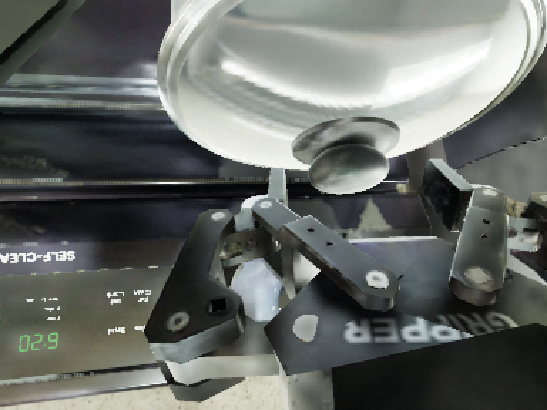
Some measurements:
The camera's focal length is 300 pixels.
Q1. Which of these two is further from the camera: point 143,200, point 308,268?
A1. point 143,200

Q2. From the camera's point of view, is point 126,383 or point 473,239 farther away?
A2. point 126,383

Q3. Of the two, point 210,238 and point 153,285, which one is farther back?
A3. point 153,285

